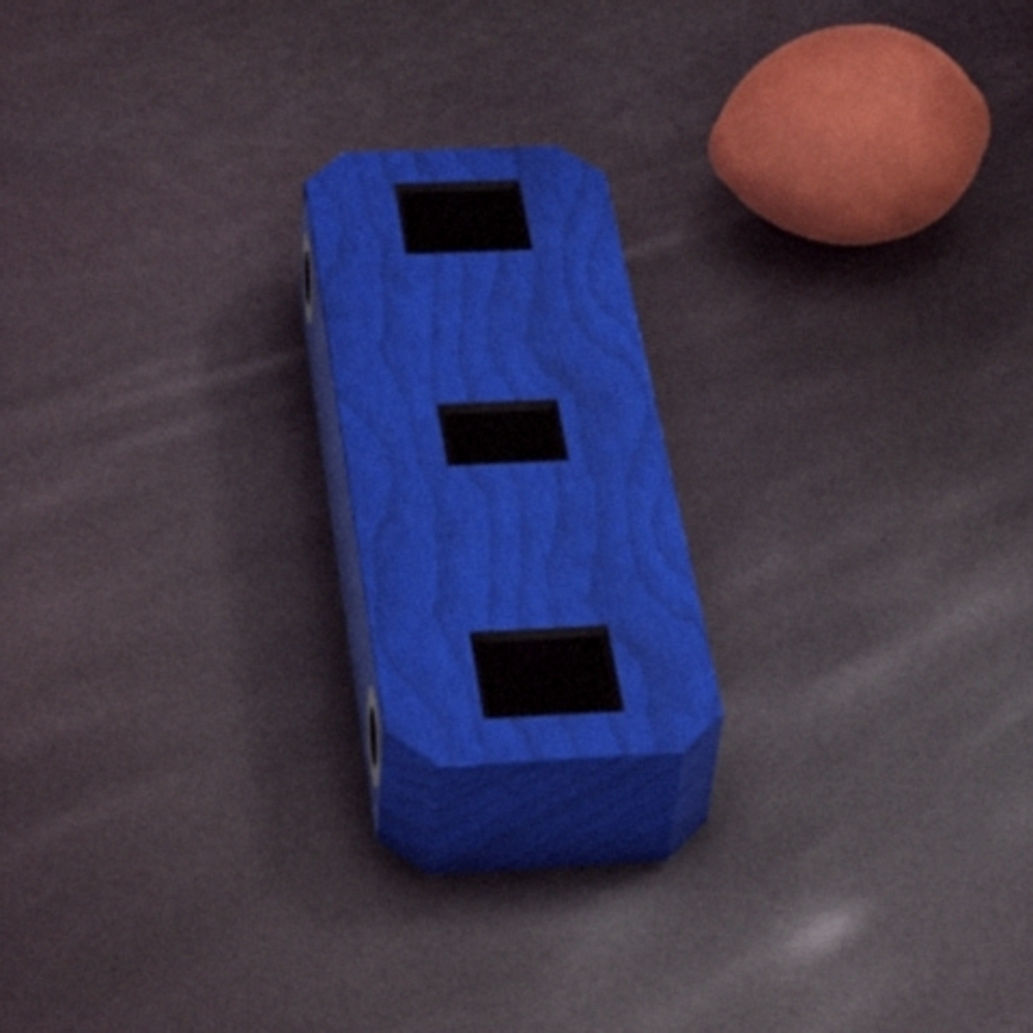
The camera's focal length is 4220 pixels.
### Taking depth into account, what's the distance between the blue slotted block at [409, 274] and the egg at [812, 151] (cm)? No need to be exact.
8

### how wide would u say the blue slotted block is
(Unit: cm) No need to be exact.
6

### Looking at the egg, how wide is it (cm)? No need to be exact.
5

